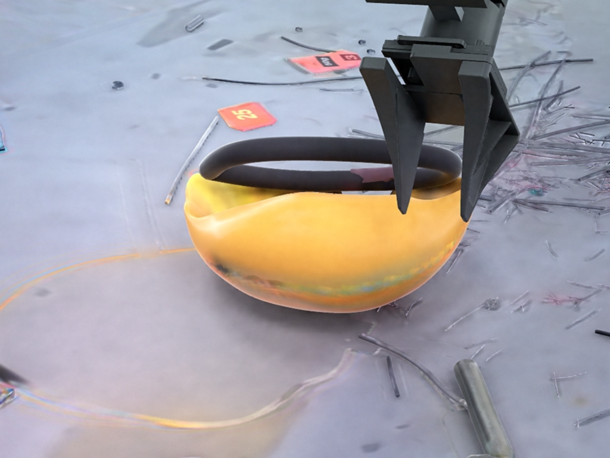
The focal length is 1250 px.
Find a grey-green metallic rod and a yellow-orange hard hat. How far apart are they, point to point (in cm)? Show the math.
Grey-green metallic rod: at (475, 394), depth ≈ 94.5 cm
Yellow-orange hard hat: at (276, 247), depth ≈ 98.8 cm
Offset in the image plane ≈ 18.8 cm
Depth offset = 98.8 − 94.5 = 4.3 cm
Straight-line distance = √(offset in the image plane² + depth offset²) = √(18.8² + 4.3²) = 19.3 cm
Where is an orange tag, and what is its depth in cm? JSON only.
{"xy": [252, 120], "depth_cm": 142.9}
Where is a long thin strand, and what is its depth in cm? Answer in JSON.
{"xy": [358, 77], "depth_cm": 152.2}
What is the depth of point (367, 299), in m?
1.01
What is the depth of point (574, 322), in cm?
105.3
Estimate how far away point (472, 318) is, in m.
1.07
